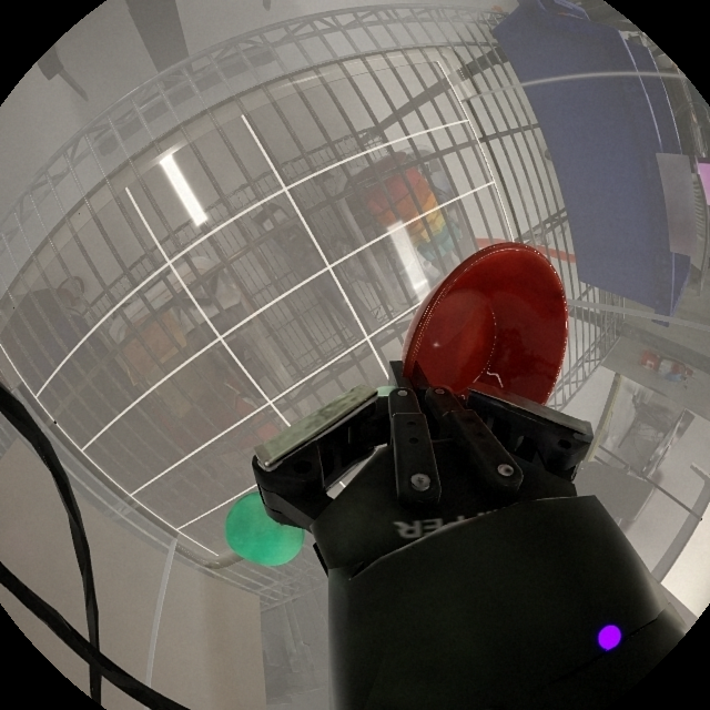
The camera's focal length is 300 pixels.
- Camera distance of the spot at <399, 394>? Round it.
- 13 cm
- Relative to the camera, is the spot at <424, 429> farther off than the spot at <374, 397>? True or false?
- False
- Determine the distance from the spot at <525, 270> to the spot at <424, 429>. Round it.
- 15 cm
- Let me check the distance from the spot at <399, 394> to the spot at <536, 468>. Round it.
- 6 cm
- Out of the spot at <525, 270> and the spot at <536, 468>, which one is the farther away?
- The spot at <525, 270>
